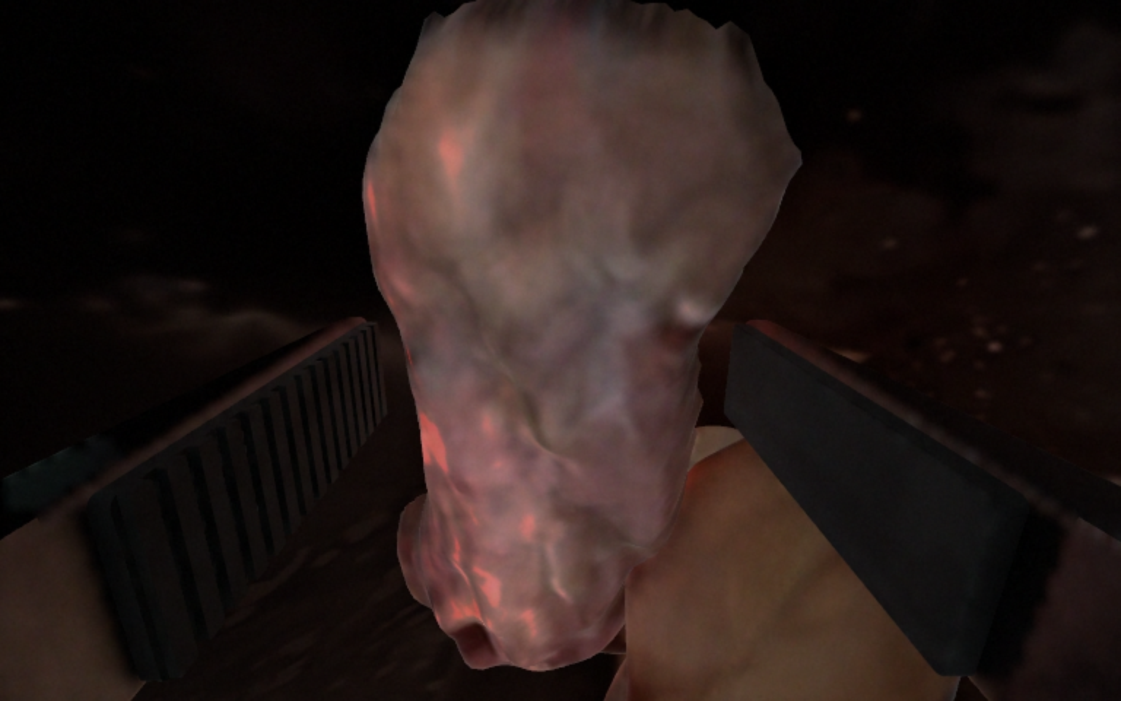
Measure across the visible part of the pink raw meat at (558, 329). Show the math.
Physical size ≈ 7.4 cm
Endpoints: (372, 264), (697, 378)
Size in the image = √((697 - 372)² + (378 - 264)²) = 344 px
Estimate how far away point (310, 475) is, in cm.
7.2
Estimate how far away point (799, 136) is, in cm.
10.9
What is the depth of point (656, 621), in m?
0.13
